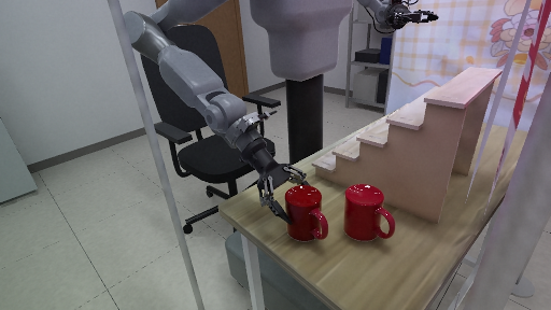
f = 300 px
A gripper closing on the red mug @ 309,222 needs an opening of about 0.073 m.
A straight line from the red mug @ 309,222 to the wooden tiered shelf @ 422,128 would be 0.301 m long.
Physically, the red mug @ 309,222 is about 0.119 m in length.
